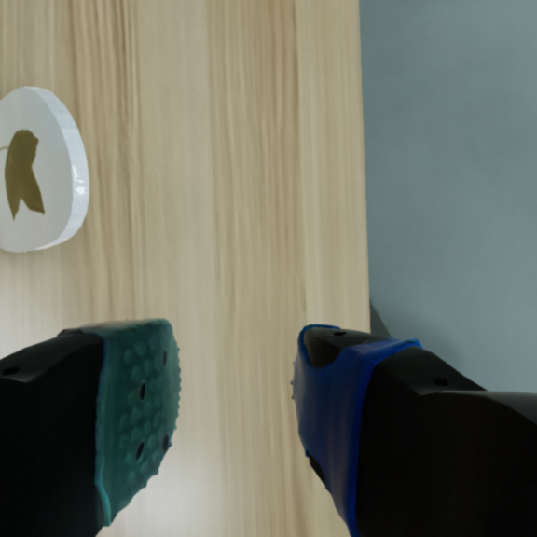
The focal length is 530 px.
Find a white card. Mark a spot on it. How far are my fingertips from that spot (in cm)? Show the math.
Where the fingertips would meet: at (240, 342), depth ≈ 10.8 cm
White card: at (24, 153), depth ≈ 20.3 cm
Ahead = object depth - fingertip depth = 20.3 - 10.8 = 9.5 cm
Right of the fingertips ≈ -8.6 cm
Down from the fingertips ≈ -5.9 cm
Distance = √(ahead² + right² + down²) = √(9.5² + (-8.6)² + (-5.9)²) = 14.1 cm
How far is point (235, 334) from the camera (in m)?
0.338
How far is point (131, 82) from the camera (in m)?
0.294
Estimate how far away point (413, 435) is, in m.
0.064
